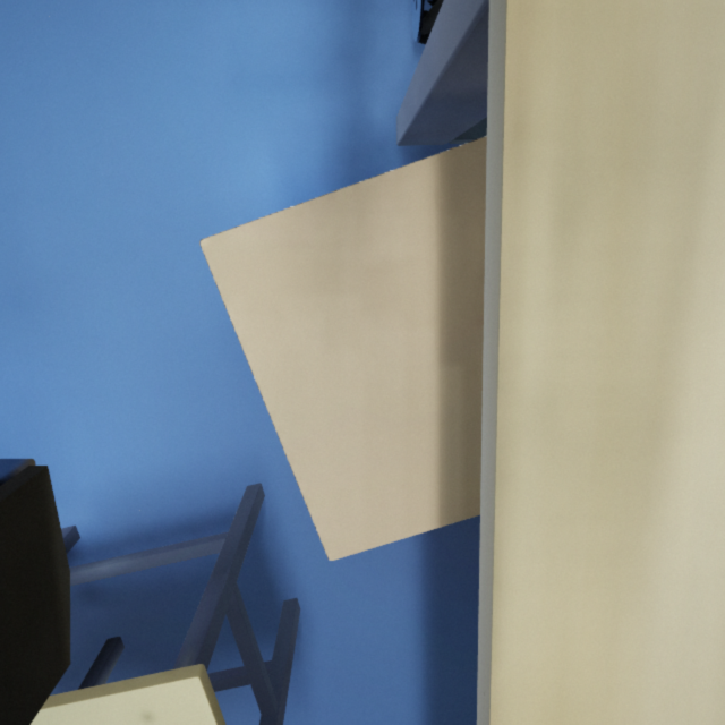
Where along the depth axis is point [361, 281], counting from the camera? [mm] Format: JSON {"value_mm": 479}
Between point [433, 487] and point [37, 604], which is at greater depth? Format: JSON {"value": "point [433, 487]"}
Distance of point [461, 175] from the lens? [mm] Format: JSON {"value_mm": 459}
